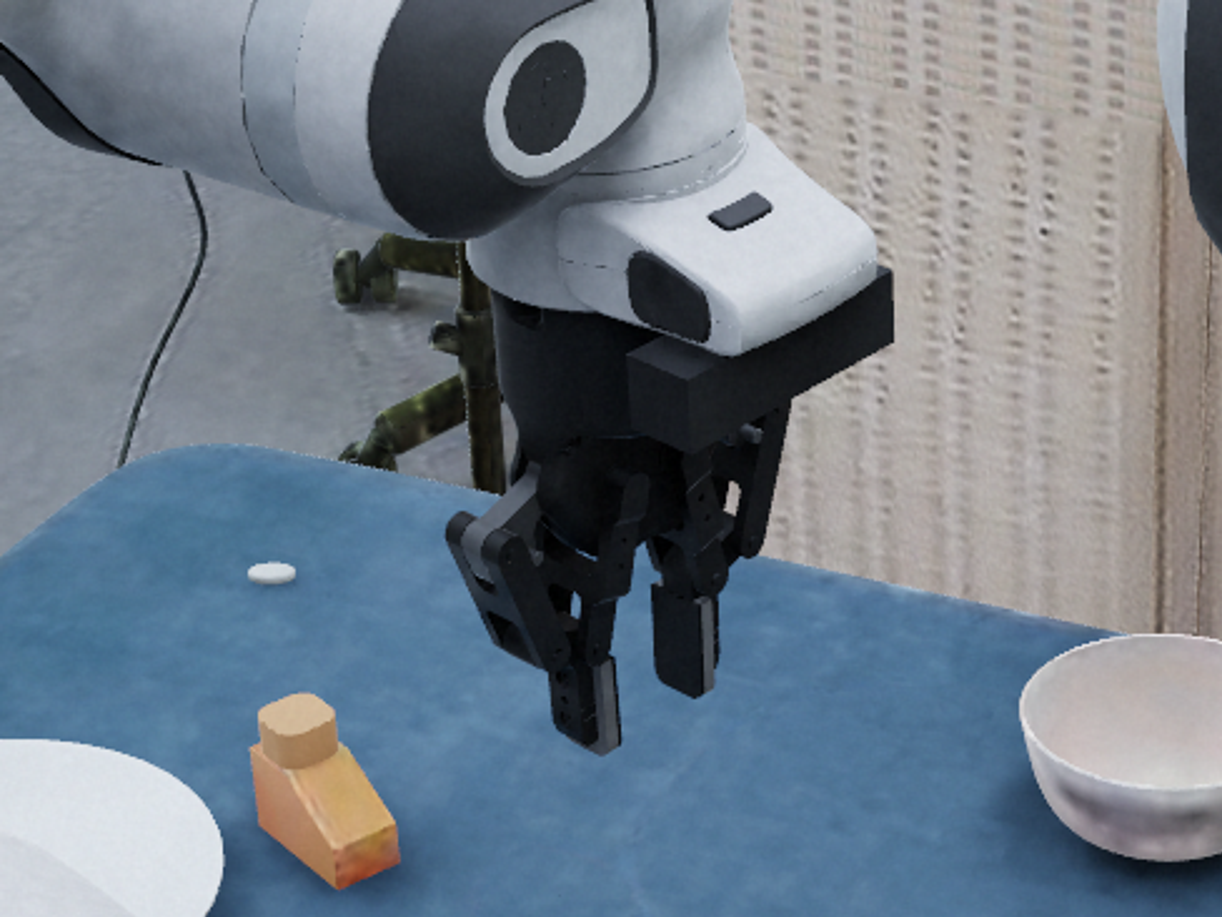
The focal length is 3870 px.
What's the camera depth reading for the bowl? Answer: 1.63 m
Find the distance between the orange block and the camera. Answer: 1.58 m
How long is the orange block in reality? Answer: 0.08 m
